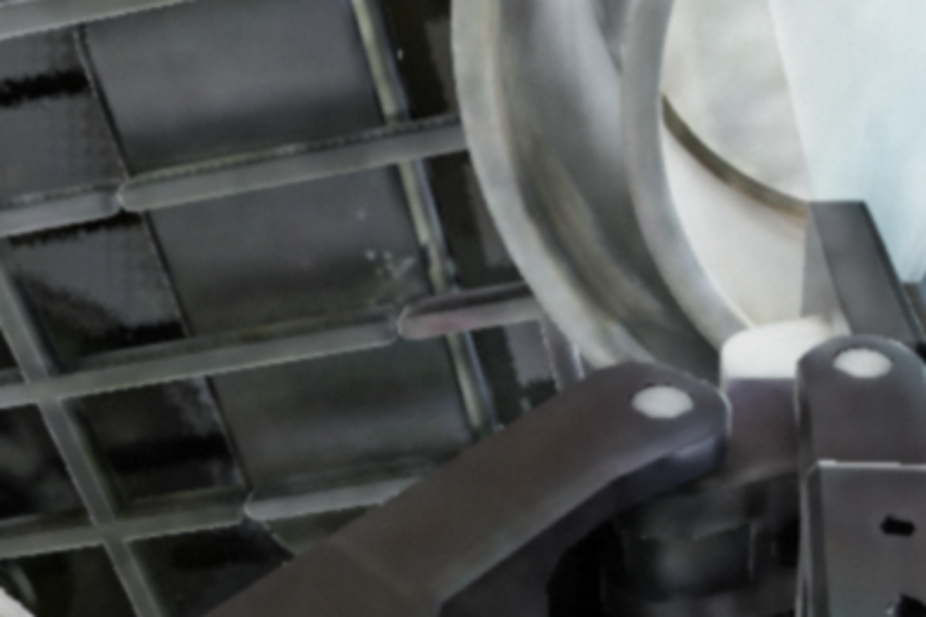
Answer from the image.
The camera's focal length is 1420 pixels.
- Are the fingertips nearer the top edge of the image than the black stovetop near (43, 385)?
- Yes.
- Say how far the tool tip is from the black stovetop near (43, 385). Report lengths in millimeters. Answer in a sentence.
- Right now, the black stovetop is 294 mm from the gripper tips.
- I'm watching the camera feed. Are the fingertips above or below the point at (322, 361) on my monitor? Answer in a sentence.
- The fingertips appear above the point at (322, 361) in the 2D image.
